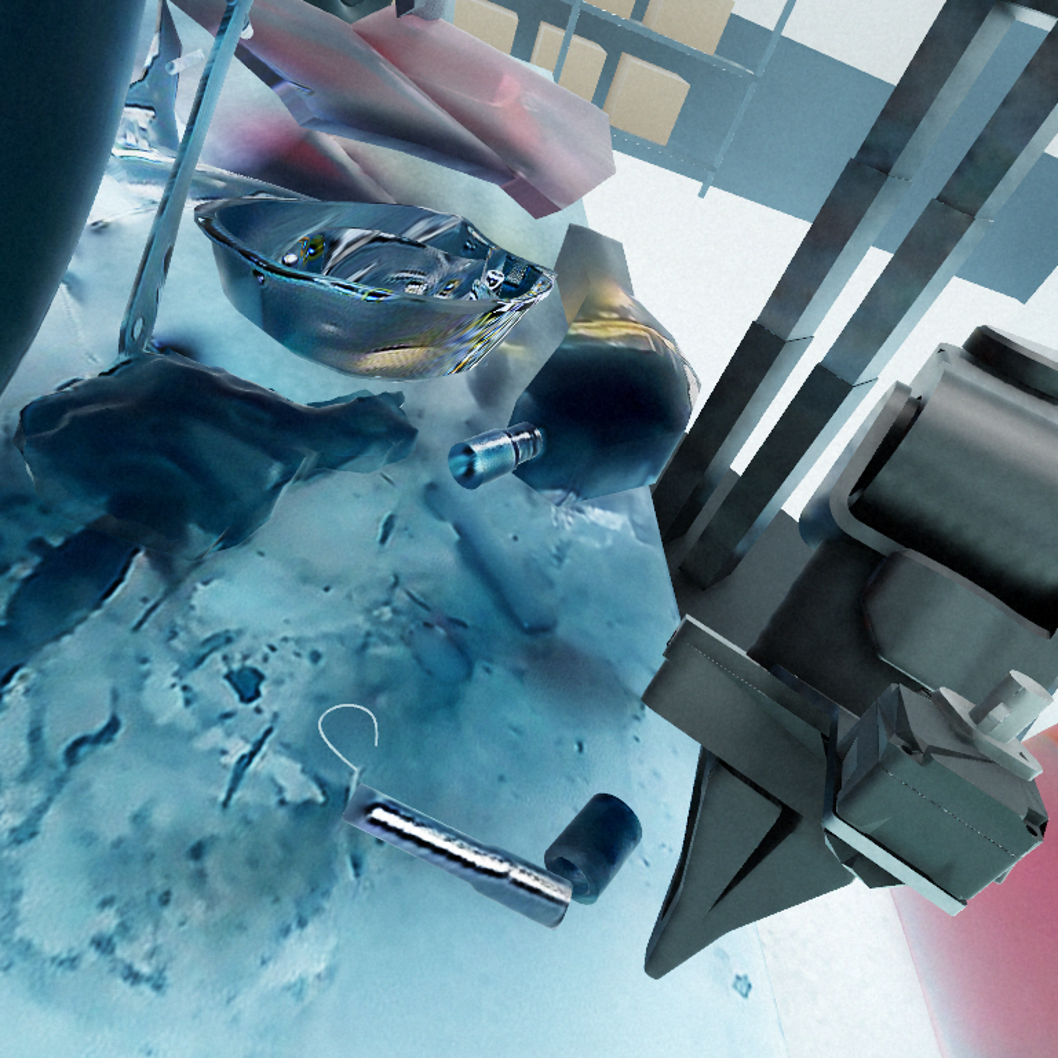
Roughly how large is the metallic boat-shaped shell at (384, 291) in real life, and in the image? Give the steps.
Actual size ≈ 20.0 cm
Edges: (219, 277), (534, 305)
Apparent size = sqrt((534 - 219)^2 + (305 - 277)^2) = 316 px
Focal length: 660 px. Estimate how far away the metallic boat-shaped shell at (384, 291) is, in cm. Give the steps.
Distance from the camera = focal length * actual size / apparent size = 660 * 20.0 / 316 = 41.8 cm
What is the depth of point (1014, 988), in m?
0.783
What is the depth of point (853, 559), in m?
0.194
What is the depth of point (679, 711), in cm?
18.8
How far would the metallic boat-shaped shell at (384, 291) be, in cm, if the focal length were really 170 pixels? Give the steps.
Distance from the camera = focal length * actual size / apparent size = 170 * 20.0 / 316 = 10.8 cm
